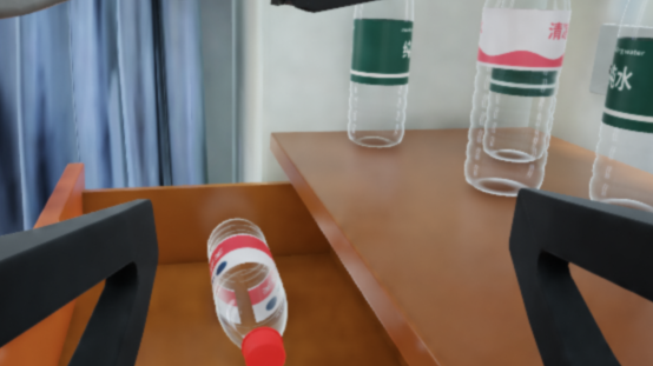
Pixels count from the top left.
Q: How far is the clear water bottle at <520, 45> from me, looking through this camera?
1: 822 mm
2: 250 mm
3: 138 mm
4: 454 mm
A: 4
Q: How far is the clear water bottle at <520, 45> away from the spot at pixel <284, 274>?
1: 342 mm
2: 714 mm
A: 1
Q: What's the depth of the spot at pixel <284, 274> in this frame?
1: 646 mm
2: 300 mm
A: 1
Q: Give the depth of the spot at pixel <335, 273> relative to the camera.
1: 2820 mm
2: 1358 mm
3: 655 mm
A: 3
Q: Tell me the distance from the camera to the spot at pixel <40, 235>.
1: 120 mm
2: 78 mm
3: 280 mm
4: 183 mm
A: 2
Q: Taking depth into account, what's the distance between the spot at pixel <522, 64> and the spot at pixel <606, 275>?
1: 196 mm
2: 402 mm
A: 2
